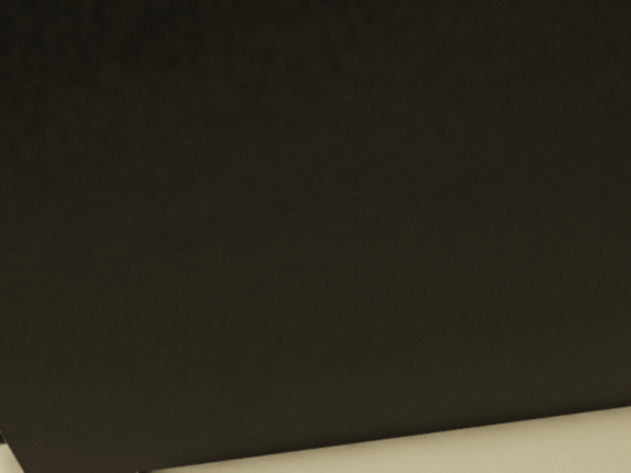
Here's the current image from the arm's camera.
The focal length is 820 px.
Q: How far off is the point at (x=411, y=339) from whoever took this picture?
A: 20.4 centimetres
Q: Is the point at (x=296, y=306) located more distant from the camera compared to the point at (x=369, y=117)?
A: Yep
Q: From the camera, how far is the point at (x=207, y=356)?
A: 20.1 centimetres
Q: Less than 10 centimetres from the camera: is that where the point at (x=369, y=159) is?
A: Nope
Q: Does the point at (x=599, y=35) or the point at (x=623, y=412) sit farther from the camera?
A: The point at (x=623, y=412)
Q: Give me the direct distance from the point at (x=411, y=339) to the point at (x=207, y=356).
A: 5.1 centimetres
